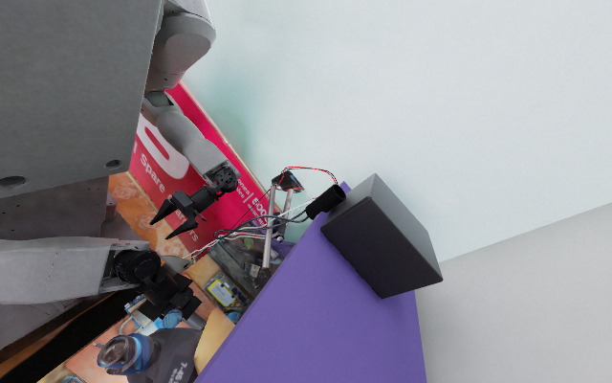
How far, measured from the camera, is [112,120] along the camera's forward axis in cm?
30.6

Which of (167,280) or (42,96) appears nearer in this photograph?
(42,96)

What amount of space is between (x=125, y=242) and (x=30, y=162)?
18.8 centimetres

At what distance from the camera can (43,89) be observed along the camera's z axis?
0.22 metres

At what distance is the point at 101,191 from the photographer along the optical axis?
49.2 centimetres

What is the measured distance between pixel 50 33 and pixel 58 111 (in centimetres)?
10.4

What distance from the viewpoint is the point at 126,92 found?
0.29m

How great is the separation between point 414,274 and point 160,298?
0.55 m

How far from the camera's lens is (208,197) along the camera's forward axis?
0.53 m

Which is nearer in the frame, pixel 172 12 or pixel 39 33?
pixel 39 33

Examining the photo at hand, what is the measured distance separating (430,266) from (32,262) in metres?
0.64

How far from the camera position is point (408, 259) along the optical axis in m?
0.30

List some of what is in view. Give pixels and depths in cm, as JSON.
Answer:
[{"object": "opened phone", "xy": [229, 291], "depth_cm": 63.0}, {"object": "black box", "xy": [378, 228], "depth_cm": 30.3}]

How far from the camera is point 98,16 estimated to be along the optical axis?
0.682ft

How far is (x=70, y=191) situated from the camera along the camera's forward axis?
1.397 ft

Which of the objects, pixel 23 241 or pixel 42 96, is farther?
pixel 23 241

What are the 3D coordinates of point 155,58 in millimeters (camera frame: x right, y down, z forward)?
(-348, -306, 419)

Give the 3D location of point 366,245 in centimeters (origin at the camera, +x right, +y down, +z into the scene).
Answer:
(10.8, 9.6, 32.3)
